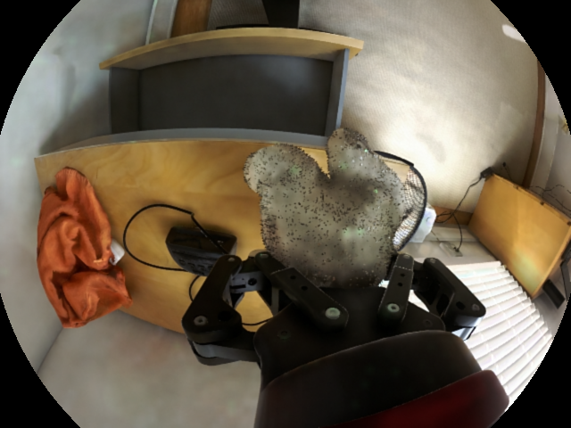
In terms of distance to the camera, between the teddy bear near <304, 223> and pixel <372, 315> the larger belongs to the teddy bear near <304, 223>.
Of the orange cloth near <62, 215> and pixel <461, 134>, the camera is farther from pixel <461, 134>.
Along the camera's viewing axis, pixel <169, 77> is 0.53 m out.
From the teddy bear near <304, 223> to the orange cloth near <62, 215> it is 0.43 m.
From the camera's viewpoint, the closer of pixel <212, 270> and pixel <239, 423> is pixel <212, 270>.
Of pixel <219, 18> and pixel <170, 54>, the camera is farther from pixel <219, 18>.
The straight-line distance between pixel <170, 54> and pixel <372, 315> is 0.74 m.
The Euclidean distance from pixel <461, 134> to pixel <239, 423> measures 1.56 m.
